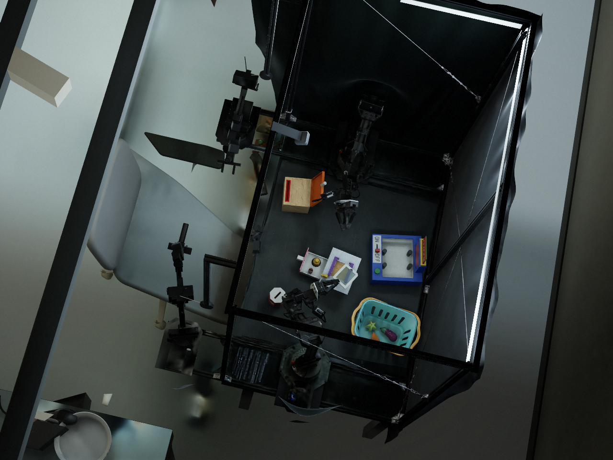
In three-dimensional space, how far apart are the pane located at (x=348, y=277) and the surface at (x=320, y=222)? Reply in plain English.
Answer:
approx 0.38m
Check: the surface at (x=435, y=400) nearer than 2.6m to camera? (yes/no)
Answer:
No
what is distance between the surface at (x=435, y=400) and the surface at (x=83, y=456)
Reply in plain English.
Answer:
Around 1.35m, point to point.
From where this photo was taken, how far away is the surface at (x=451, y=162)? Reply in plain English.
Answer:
The depth is 4.72m.
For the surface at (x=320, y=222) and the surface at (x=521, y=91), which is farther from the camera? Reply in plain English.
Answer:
The surface at (x=320, y=222) lies farther out.
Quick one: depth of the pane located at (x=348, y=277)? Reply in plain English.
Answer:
Depth: 4.32m.
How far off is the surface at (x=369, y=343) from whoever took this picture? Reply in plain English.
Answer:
I'd estimate 3.13m.
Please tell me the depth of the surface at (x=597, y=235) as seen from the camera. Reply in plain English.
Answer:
I'd estimate 4.87m.
